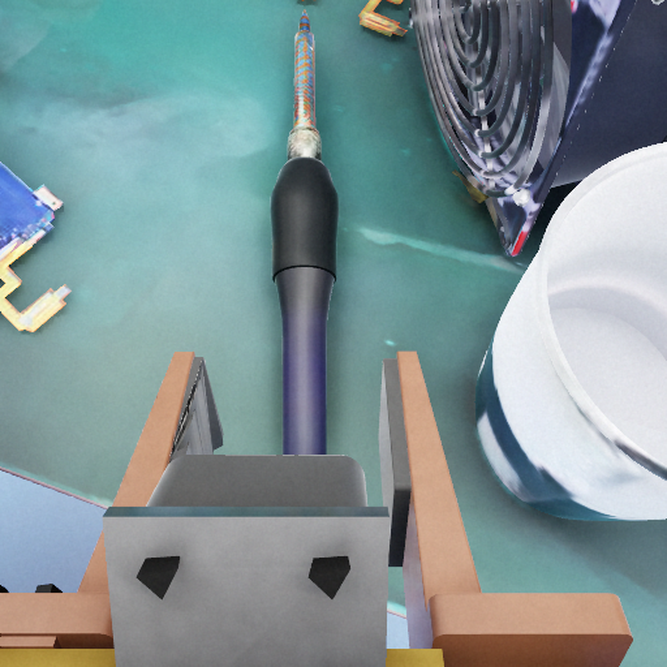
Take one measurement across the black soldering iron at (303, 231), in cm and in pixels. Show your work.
Real size ≈ 2.2 cm
Edge pixels: (270, 231), (337, 231)
Size in the image = 337 − 270 = 67 px
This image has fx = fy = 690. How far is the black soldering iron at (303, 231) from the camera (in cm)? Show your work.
Depth = focal length × real size ÷ size in the image = 690 × 2.2 ÷ 67 = 22.7 cm
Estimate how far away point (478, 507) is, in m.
0.211
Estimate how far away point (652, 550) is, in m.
0.205
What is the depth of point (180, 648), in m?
0.068
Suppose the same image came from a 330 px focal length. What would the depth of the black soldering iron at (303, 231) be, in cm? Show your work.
Depth = focal length × real size ÷ size in the image = 330 × 2.2 ÷ 67 = 10.8 cm
